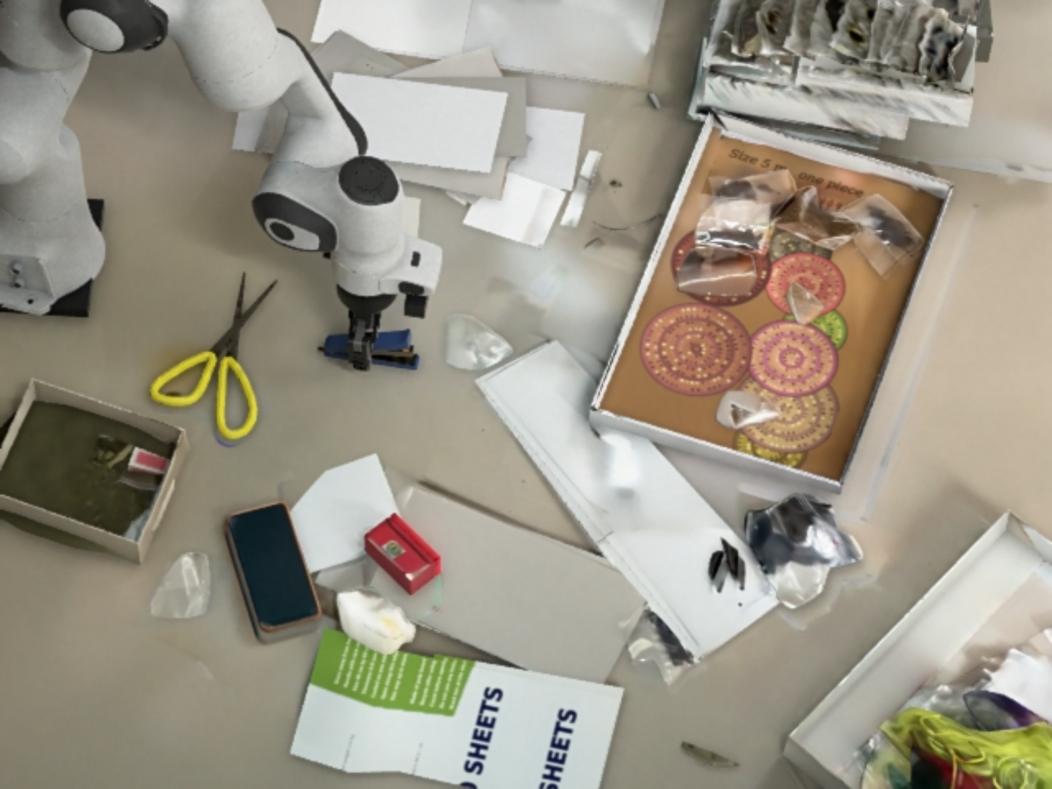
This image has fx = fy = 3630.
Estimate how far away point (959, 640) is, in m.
4.305
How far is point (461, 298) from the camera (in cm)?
456.7
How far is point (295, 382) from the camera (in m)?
4.491
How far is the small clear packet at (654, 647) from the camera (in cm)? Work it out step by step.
Real span ≈ 8.3 cm
Edge pixels: (636, 626), (680, 676)
Span in the image = √((680 - 636)² + (676 - 626)²) = 67 px
Distance = focal length × real span / span in the image = 3630 × 8.3 / 67 = 449.7 cm
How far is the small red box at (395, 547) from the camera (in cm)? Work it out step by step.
Real span ≈ 9.4 cm
Edge pixels: (374, 526), (430, 581)
Span in the image = √((430 - 374)² + (581 - 526)²) = 78 px
Distance = focal length × real span / span in the image = 3630 × 9.4 / 78 = 437.5 cm
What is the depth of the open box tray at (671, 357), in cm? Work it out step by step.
Real span ≈ 32.8 cm
Edge pixels: (651, 258), (894, 347)
Span in the image = √((894 - 651)² + (347 - 258)²) = 259 px
Distance = focal length × real span / span in the image = 3630 × 32.8 / 259 = 459.7 cm
